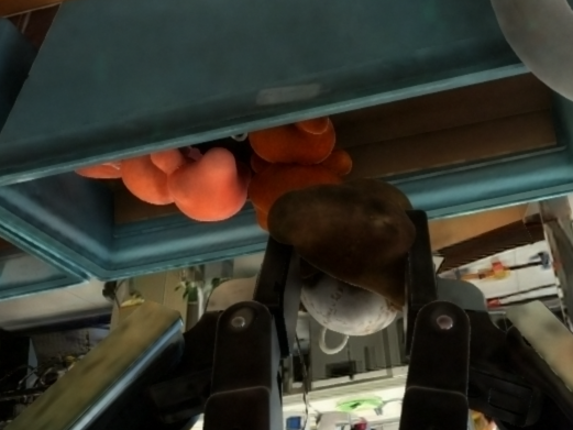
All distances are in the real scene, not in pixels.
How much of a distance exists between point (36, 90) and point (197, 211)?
0.087 metres

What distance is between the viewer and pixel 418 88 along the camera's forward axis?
187 millimetres

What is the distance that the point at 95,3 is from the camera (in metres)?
0.293

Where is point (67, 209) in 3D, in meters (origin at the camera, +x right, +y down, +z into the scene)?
(-0.103, -0.004, 0.290)

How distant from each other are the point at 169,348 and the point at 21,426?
0.090 feet

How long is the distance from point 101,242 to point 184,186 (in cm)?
7.8

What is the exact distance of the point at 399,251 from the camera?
141mm

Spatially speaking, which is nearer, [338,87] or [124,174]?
[338,87]

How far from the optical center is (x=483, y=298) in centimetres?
12.9

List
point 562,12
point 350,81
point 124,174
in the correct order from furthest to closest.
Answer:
point 124,174, point 350,81, point 562,12

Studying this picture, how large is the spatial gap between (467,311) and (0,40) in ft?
0.926

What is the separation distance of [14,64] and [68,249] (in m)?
0.104

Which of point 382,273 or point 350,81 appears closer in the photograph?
point 382,273

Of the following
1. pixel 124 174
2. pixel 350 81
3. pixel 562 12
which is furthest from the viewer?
pixel 124 174

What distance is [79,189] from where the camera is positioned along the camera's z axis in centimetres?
30.0

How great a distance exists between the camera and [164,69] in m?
0.246

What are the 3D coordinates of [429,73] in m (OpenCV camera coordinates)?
(0.052, -0.051, 0.194)

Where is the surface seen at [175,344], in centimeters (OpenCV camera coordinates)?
(-2.2, 2.7, 12.3)

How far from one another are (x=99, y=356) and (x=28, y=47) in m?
0.262

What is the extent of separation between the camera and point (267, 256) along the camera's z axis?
145mm

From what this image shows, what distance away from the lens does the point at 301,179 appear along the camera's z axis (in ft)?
0.768

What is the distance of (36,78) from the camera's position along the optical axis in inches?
10.69
